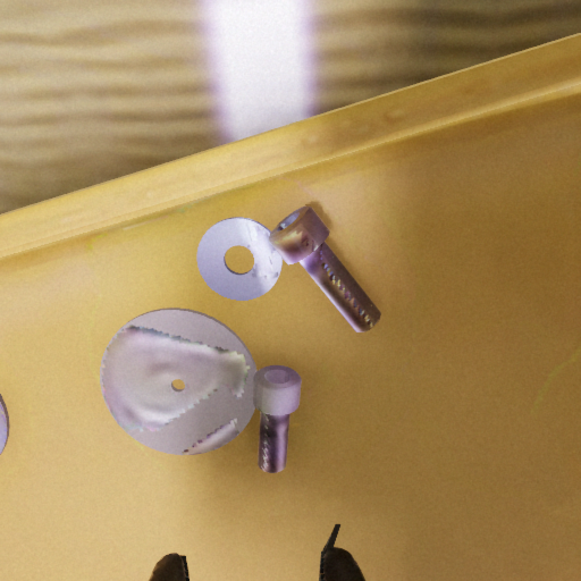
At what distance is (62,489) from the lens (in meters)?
0.156

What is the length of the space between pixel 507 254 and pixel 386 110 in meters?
0.072

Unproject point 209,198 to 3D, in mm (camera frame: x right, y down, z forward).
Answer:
(-15, -17, 125)

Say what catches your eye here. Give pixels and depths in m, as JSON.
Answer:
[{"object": "bolt", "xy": [283, 400], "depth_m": 0.132}, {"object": "smallest silver washer", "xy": [242, 288], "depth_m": 0.133}]

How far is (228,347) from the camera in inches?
5.43

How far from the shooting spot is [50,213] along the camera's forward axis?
7.0 cm

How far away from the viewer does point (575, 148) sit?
120 mm

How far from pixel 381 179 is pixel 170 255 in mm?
44

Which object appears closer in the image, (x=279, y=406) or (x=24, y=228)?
(x=24, y=228)

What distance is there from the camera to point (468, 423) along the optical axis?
0.140 meters

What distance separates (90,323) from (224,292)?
0.030 metres

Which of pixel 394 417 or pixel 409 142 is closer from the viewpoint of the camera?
pixel 409 142

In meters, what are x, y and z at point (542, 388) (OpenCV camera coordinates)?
(0.051, 0.020, 0.136)

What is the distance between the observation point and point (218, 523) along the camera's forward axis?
15.5 centimetres

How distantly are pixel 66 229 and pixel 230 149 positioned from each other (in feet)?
0.064

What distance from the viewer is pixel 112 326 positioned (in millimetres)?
141

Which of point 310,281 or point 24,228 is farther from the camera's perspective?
point 310,281

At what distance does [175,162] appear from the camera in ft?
0.222
